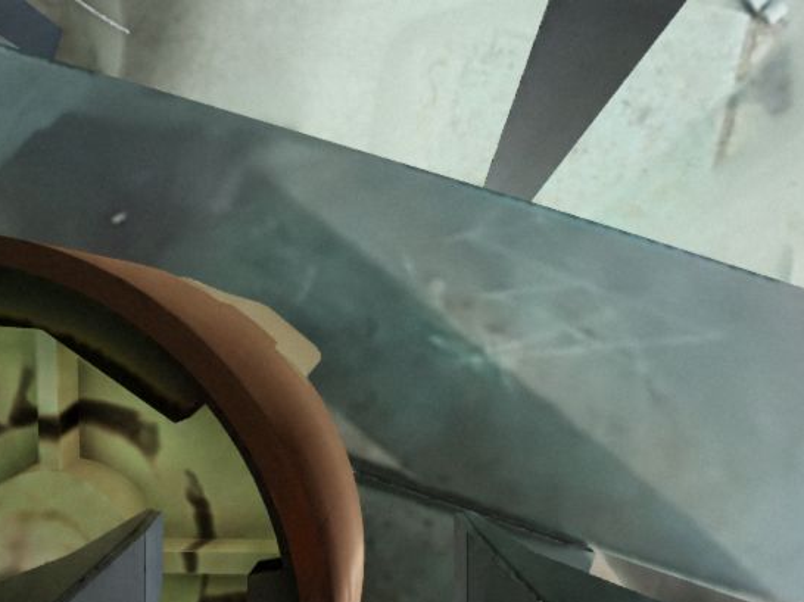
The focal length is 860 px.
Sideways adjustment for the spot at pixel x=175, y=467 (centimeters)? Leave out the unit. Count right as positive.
-3.1
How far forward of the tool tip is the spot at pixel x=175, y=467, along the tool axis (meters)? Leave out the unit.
0.056
